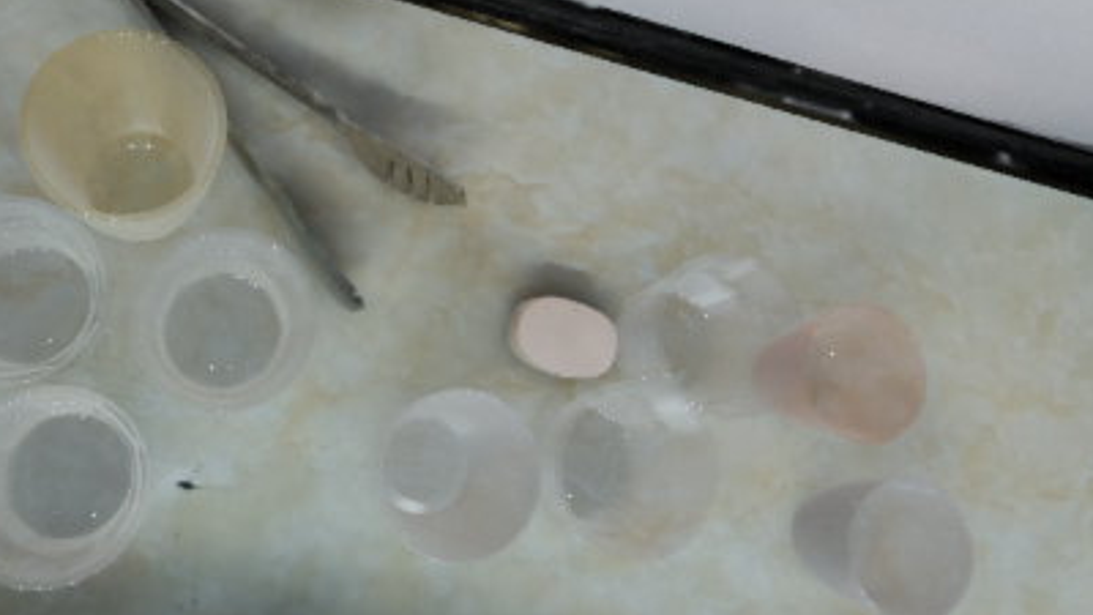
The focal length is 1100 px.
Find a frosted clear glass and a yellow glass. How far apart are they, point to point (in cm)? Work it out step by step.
Frosted clear glass: at (454, 498), depth ~ 58.8 cm
Yellow glass: at (165, 118), depth ~ 56.3 cm
Offset across the image ~ 25.1 cm
Depth offset = 58.8 - 56.3 = 2.5 cm
Total distance = sqrt(offset across the image**2 + depth offset**2) = sqrt(25.1**2 + 2.5**2) = 25.2 cm
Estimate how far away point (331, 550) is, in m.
0.57
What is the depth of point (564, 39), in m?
0.69
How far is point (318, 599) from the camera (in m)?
0.57
